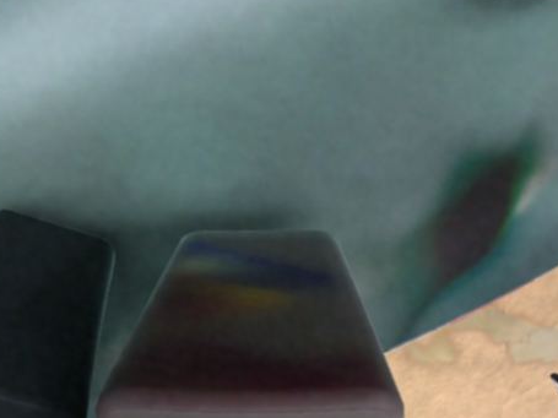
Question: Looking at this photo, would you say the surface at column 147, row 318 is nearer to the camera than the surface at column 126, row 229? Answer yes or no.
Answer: yes

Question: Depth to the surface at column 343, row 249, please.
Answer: approximately 0.208m

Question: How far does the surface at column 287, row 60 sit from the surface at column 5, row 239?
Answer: approximately 0.123m

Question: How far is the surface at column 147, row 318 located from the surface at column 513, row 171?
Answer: approximately 0.188m

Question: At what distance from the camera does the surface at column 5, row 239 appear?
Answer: approximately 0.149m

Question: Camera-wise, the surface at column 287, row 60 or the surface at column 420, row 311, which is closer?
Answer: the surface at column 287, row 60

